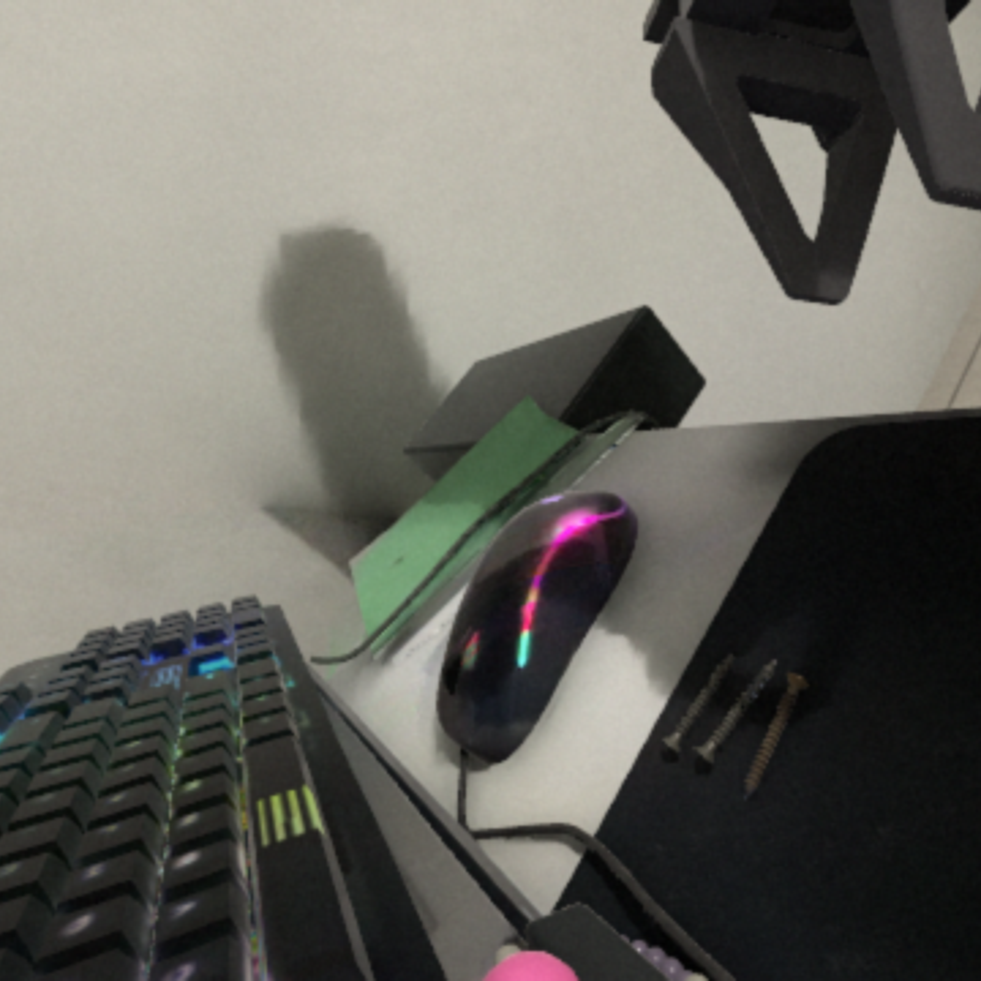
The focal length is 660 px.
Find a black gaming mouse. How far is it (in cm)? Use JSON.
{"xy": [527, 617], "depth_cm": 27.3}
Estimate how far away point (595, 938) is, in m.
0.15
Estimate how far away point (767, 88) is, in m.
0.17
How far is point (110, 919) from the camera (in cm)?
13.8
